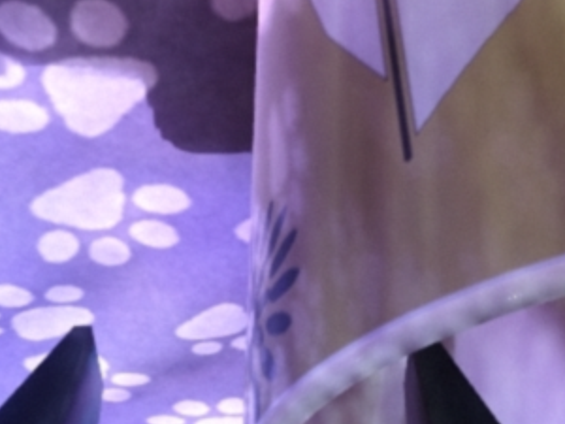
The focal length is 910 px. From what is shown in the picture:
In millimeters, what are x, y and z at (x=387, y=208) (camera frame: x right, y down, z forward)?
(9, 0, 79)

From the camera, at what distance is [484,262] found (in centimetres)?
6.9

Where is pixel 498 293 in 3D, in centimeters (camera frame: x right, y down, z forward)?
(1.6, 0.6, 6.7)

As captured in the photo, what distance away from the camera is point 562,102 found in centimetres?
7.4

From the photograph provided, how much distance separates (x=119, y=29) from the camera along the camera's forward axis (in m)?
0.158

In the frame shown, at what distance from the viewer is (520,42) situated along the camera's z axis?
0.080m

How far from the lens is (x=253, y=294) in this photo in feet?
0.324

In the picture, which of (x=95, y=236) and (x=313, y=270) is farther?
(x=95, y=236)

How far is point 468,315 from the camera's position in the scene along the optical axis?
0.068m

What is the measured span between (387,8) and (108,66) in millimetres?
83

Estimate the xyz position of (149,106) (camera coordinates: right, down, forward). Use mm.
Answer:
(-25, -20, 173)

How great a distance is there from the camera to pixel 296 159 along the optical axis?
0.312 ft

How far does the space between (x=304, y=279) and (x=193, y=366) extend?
18.0cm

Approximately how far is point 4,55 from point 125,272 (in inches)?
2.79

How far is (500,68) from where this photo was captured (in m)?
0.079

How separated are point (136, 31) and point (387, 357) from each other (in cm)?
10.2

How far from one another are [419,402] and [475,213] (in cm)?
3.3

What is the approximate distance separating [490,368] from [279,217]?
0.067 m

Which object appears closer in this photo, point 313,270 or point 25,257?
point 313,270

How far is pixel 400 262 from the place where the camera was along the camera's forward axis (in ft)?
0.244
